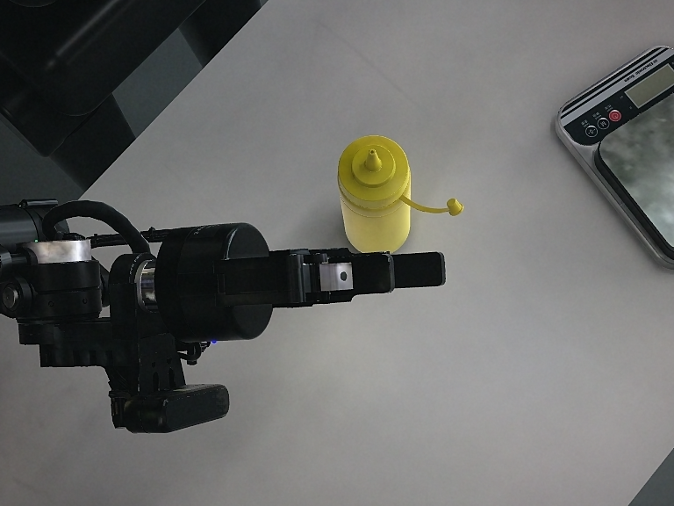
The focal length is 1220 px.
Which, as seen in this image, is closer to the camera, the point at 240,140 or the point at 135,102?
the point at 240,140

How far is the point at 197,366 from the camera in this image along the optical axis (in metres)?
1.18

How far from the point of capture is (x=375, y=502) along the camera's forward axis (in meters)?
1.14

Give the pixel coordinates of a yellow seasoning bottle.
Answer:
(375, 231)

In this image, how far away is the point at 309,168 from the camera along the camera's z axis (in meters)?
1.23

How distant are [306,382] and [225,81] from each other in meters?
0.33

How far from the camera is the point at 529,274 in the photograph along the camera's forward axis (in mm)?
1190

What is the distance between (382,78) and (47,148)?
37.7 cm

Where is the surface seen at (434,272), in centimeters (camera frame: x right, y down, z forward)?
(6.2, 1.3, 77.4)

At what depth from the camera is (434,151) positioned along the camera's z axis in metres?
1.23

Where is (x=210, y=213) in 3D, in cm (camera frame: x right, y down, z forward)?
(-12.7, -3.9, 122.5)

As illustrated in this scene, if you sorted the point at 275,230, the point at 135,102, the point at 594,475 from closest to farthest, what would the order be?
the point at 594,475, the point at 275,230, the point at 135,102

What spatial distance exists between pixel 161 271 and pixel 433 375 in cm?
46.6

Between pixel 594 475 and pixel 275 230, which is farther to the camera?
pixel 275 230

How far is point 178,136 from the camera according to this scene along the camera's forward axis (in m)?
1.25

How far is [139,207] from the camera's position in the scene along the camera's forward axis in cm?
123.1

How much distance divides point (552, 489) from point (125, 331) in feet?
1.67

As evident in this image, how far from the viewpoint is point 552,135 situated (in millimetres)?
1229
